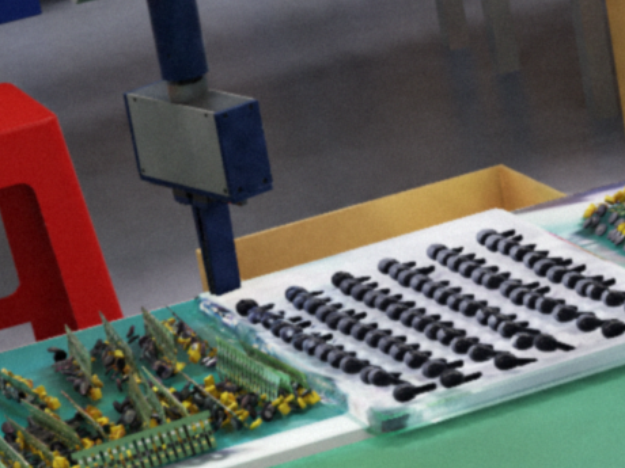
**Question:** Distance between point <567, 266> and point <366, 360> please
Give it in m.
**Answer:** 0.25

**Question:** Order point <453, 448> and point <105, 309> by distance to the camera: which is closest?
**Answer:** point <453, 448>

**Question:** Estimate how far from the lens point <366, 360> is. Give it in m.
**Answer:** 3.12

**Question:** the camera and point <231, 265> more than 7 metres apart? Yes or no?
**Answer:** no

**Question:** How much distance separates the camera from point <540, 442>, in m?
**Answer:** 2.94

